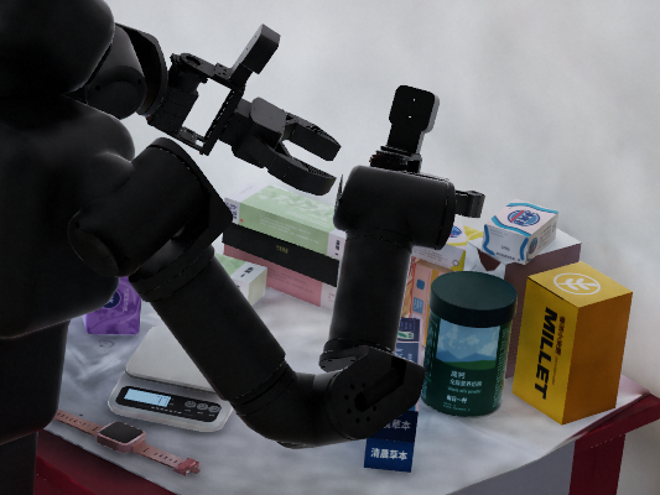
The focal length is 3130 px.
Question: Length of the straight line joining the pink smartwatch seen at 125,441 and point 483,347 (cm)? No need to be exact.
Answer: 44

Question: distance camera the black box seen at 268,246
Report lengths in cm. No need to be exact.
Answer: 401

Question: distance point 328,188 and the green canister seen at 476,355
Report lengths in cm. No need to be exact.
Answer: 29

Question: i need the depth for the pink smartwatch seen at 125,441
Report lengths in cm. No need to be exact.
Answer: 361

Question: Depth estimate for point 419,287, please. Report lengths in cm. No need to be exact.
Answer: 389

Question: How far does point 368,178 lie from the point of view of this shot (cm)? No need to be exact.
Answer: 344

